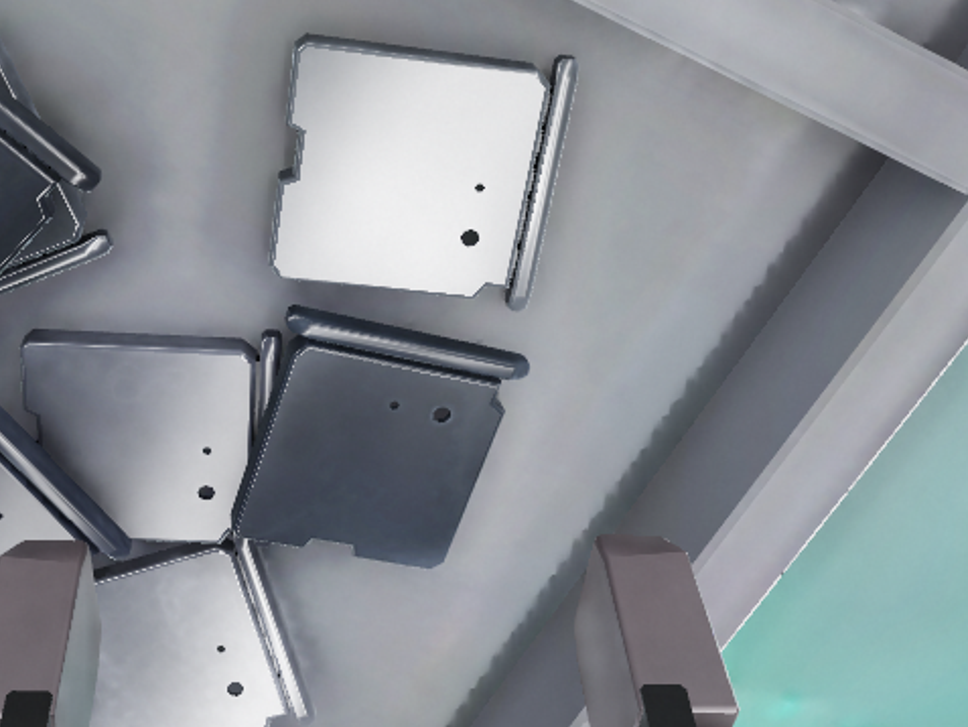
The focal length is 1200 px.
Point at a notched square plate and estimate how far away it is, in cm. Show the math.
Pixel: (386, 214)
Edges: (296, 152), (553, 185)
Size in the image = sqrt((553 - 296)**2 + (185 - 152)**2) = 259 px
Real size ~ 3.9 cm
Depth = focal length * real size / size in the image = 1200 * 3.9 / 259 = 18.1 cm
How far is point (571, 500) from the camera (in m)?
0.206
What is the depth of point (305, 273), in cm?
18.4
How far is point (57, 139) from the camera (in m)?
0.168
